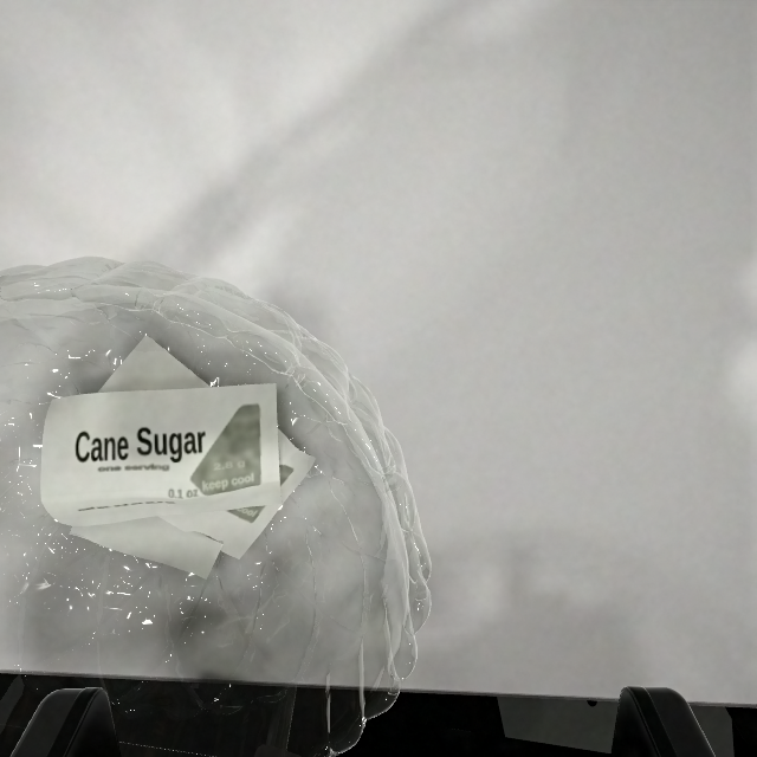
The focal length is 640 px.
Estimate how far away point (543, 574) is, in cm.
19.1
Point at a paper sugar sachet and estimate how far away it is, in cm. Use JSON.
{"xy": [224, 464], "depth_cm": 15.7}
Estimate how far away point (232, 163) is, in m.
0.14
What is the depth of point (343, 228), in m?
0.15
